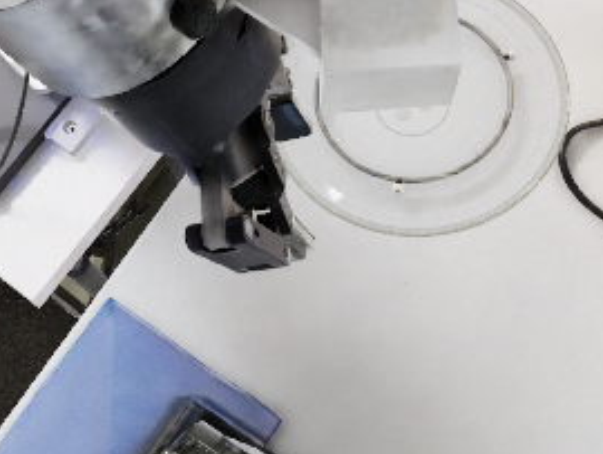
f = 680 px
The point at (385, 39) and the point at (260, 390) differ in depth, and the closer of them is the point at (385, 39).
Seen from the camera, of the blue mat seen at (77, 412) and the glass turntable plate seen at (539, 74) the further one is the glass turntable plate.
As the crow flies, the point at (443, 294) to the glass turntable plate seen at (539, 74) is 0.221 m.
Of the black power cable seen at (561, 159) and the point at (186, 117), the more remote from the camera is the black power cable seen at (561, 159).
